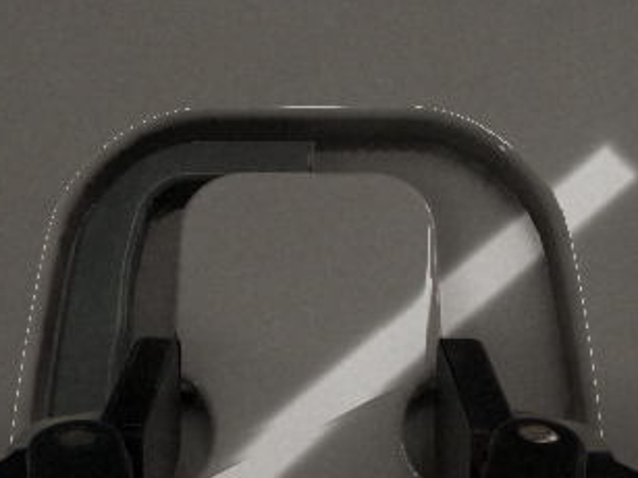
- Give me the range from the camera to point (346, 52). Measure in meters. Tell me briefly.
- The distance between the lens and point (346, 52) is 0.197 meters.
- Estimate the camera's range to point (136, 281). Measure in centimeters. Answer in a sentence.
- Seen from the camera, point (136, 281) lies at a depth of 18.7 centimeters.
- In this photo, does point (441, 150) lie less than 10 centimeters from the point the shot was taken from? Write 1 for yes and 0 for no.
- 0
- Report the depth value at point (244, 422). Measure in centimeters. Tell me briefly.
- Point (244, 422) has a depth from the camera of 16.8 centimeters.
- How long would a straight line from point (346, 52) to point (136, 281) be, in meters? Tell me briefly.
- The distance from point (346, 52) to point (136, 281) is 0.061 meters.
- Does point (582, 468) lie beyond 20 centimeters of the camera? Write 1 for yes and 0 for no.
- 0
